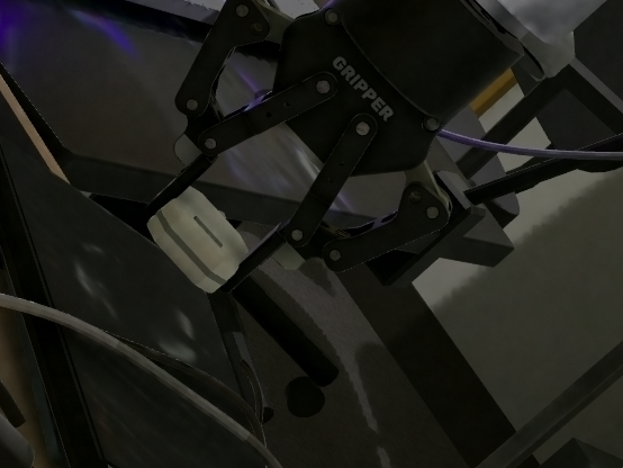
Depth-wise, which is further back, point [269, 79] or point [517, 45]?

point [269, 79]

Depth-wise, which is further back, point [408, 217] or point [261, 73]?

point [261, 73]

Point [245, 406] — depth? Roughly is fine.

120 cm

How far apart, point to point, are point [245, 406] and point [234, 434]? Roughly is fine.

2 cm

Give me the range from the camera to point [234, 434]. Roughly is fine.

119 cm

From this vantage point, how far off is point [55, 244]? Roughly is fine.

118 cm

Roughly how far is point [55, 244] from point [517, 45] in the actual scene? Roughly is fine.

22 cm

